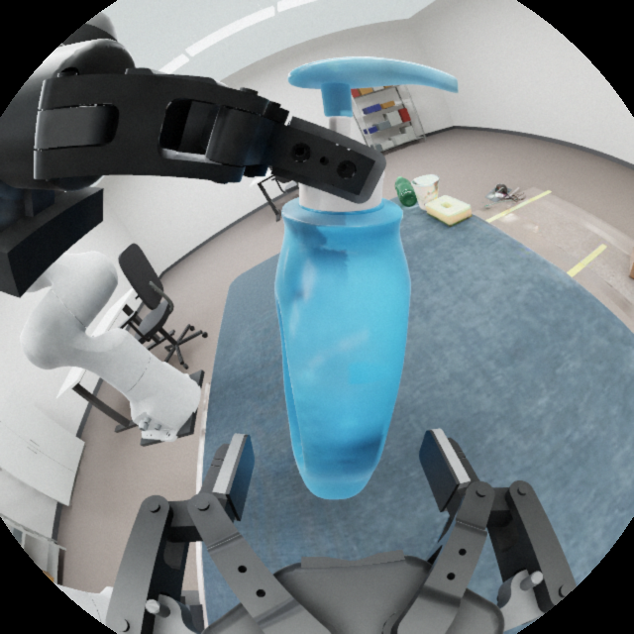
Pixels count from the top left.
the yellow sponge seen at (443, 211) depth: 547 mm
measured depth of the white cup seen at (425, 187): 582 mm
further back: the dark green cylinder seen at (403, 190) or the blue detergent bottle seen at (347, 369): The dark green cylinder
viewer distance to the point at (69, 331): 295 mm
